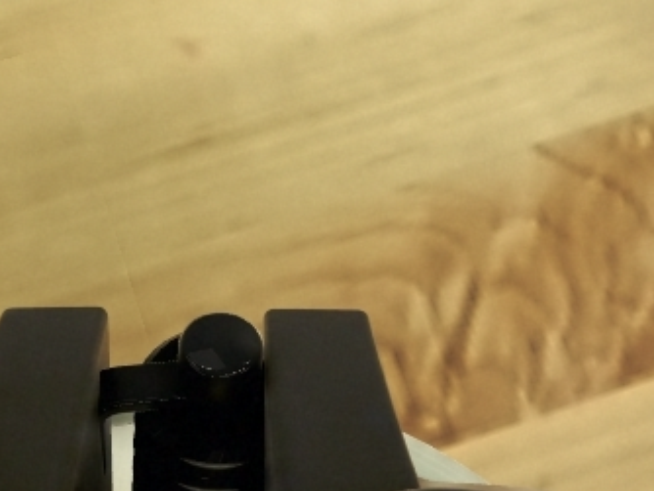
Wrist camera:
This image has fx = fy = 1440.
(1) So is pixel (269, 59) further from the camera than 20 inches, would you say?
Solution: no
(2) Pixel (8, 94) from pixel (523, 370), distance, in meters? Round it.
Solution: roughly 0.10 meters
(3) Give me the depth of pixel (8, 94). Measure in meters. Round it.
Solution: roughly 0.24 meters
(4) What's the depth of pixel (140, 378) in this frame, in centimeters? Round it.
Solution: roughly 10 centimeters
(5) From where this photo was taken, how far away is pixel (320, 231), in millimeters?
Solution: roughly 240 millimeters
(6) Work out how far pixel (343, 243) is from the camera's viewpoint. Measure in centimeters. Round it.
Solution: roughly 24 centimeters
